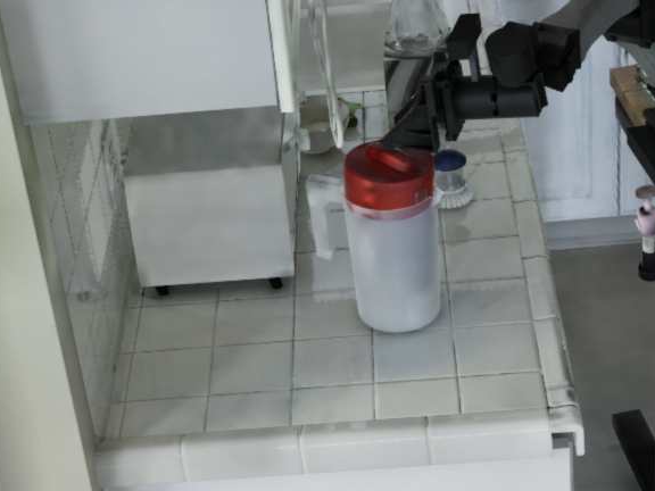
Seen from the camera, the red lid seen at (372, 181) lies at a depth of 7.2 feet.
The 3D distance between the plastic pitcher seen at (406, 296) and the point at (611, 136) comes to 5.7 feet.
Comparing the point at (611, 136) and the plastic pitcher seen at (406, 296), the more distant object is the point at (611, 136).
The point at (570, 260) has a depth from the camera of 13.4 feet.
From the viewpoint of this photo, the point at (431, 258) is 7.5 feet away.
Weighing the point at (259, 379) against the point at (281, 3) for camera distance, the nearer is the point at (281, 3).
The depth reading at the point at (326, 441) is 7.1 feet.
